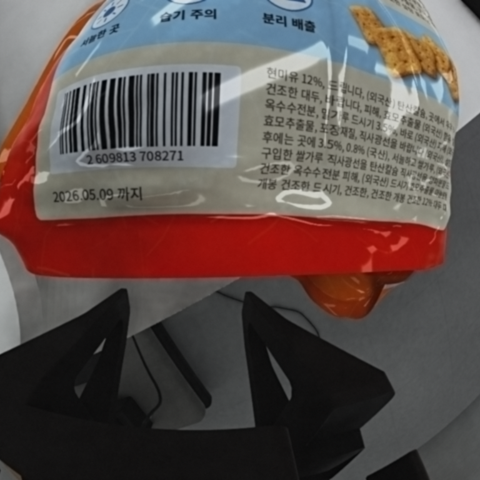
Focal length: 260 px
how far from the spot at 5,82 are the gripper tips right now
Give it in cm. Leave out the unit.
21.5
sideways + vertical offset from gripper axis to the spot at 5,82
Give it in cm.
14.6 left and 12.7 up
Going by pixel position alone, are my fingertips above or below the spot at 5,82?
below
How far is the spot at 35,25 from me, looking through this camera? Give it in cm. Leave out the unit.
13.4
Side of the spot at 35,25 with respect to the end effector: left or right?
left
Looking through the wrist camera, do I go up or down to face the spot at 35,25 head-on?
up
